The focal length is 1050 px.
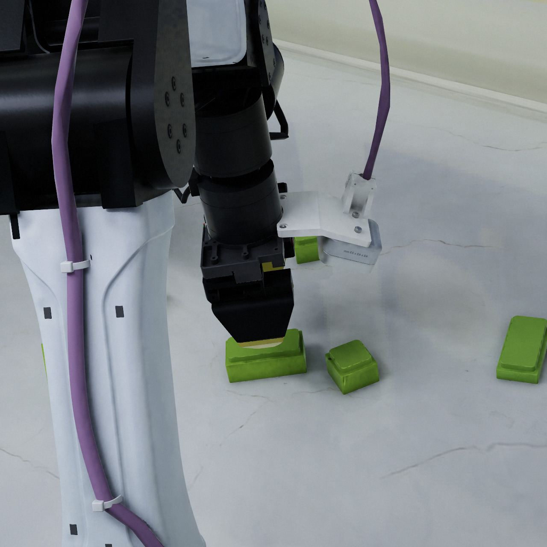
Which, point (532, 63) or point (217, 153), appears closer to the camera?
point (217, 153)

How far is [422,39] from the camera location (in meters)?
1.217

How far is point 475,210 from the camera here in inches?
39.24

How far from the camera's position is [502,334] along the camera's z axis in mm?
851

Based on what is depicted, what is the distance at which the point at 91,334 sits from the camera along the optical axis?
45.3cm

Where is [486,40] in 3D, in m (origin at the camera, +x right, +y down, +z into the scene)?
(0.235, -0.257, 1.155)

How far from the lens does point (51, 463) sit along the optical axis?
81.2 centimetres

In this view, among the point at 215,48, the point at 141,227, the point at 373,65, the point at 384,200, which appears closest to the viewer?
the point at 141,227

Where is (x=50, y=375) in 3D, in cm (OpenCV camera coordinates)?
(-9.9, 4.5, 46.4)

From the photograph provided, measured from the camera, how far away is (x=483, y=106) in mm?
1155

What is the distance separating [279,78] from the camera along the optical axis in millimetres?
785

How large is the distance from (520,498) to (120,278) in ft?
1.266

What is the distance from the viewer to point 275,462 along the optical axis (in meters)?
0.777

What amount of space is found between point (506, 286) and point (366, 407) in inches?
7.19

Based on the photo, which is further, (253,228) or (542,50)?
(542,50)

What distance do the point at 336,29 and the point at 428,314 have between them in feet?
1.773

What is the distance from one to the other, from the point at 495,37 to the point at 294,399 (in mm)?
528
